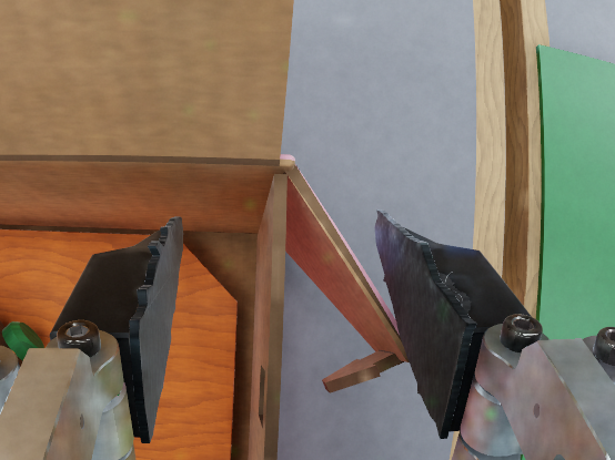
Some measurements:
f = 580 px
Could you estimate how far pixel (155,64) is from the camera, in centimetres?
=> approximately 8.6 centimetres
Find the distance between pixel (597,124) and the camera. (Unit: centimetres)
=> approximately 21.2 centimetres
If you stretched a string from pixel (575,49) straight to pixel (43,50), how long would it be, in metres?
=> approximately 0.212 metres
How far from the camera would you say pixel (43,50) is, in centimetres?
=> approximately 8.2 centimetres
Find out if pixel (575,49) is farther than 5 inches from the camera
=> yes
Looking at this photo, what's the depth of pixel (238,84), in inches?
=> approximately 3.6 inches
